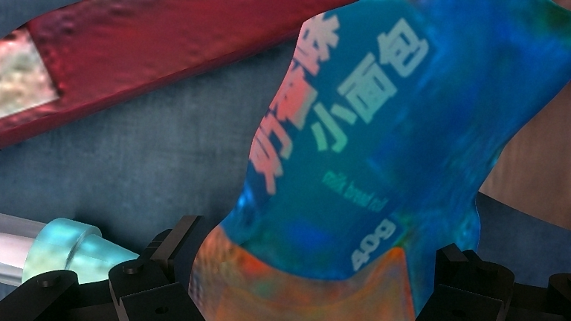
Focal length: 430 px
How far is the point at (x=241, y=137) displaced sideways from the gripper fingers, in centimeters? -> left 2.5 centimeters
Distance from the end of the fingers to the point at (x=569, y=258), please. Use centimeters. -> 10.3 centimeters
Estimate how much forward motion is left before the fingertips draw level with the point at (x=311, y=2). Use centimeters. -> 1.0 centimeters
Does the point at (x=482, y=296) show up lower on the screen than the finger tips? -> yes
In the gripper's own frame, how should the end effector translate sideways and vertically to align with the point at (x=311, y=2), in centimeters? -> right 0.1 centimeters, up 8.1 centimeters
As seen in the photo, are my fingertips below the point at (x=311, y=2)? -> yes
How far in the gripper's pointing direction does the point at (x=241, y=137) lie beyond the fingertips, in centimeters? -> 2.0 centimeters
